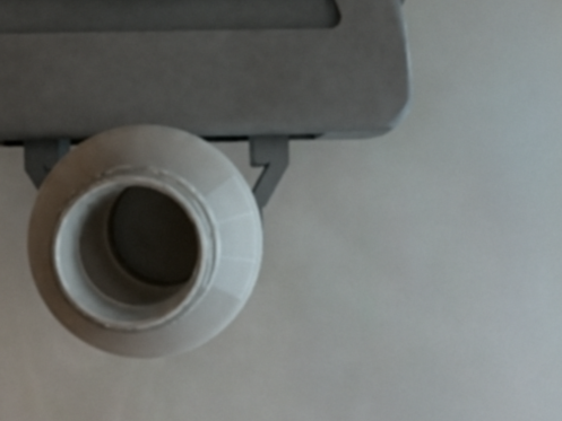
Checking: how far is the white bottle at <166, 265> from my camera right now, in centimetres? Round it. about 29 cm
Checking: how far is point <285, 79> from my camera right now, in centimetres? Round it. about 22 cm
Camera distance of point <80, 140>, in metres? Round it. about 0.23 m
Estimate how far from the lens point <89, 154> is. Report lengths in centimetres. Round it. about 15 cm
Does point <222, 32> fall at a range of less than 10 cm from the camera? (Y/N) N
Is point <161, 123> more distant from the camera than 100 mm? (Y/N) Y
